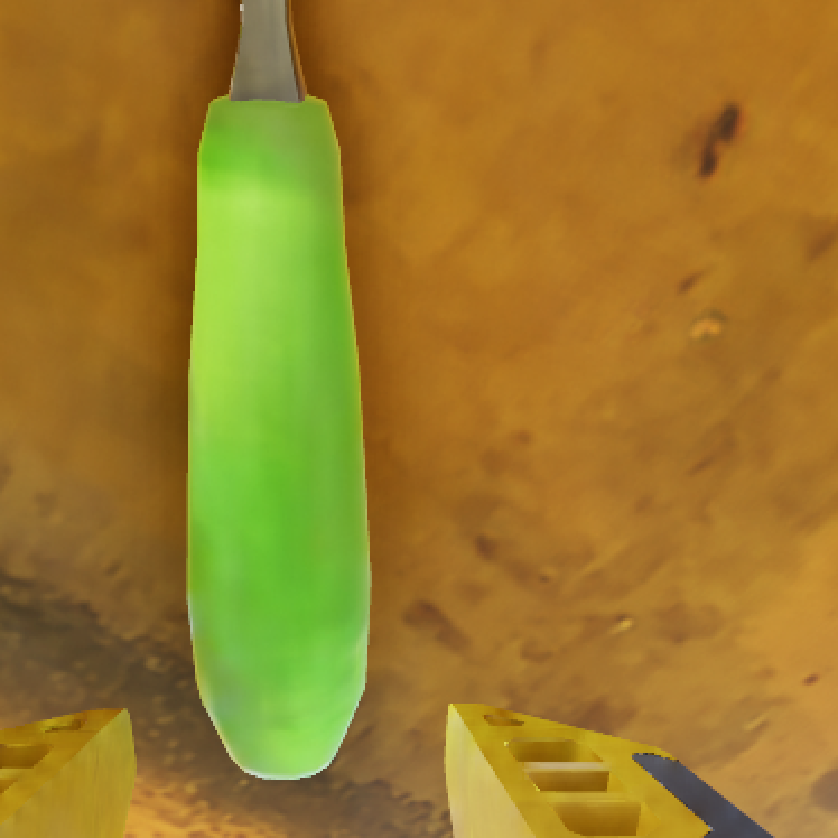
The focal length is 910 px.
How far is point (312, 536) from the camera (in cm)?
14.9
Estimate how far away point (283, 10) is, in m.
0.120
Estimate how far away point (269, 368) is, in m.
0.135
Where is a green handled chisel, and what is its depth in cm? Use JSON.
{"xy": [261, 135], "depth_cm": 12.2}
